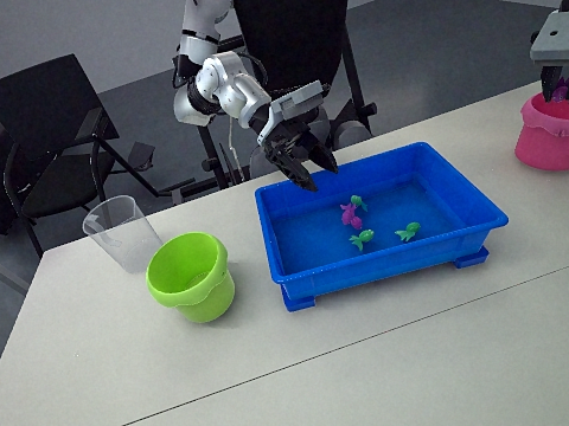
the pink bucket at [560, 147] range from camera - 49.6 cm
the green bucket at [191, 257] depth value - 47.0 cm
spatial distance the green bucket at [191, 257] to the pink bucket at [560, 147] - 60.3 cm
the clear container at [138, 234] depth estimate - 48.7 cm
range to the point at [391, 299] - 41.8 cm
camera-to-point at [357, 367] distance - 36.5 cm
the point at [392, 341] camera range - 38.0 cm
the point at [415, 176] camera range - 54.6 cm
